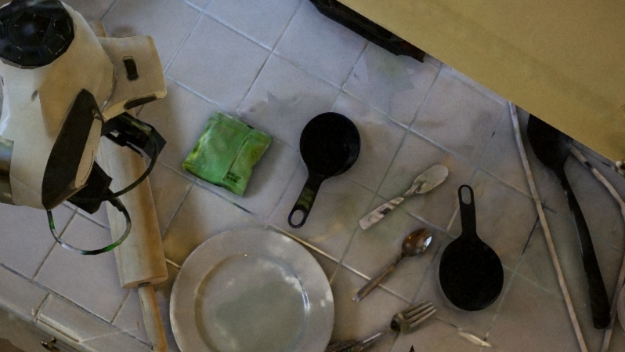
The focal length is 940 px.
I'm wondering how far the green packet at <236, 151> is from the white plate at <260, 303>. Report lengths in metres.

0.2 metres

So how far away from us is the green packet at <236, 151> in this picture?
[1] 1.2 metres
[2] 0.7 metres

1

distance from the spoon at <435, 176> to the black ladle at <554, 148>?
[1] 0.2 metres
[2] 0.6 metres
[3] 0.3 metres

1

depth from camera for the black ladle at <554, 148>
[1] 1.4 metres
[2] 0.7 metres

1

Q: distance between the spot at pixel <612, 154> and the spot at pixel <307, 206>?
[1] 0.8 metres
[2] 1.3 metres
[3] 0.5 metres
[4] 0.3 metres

3

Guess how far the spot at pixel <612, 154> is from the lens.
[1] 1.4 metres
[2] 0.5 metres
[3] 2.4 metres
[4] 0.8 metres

4

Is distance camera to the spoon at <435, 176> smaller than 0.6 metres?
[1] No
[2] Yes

1

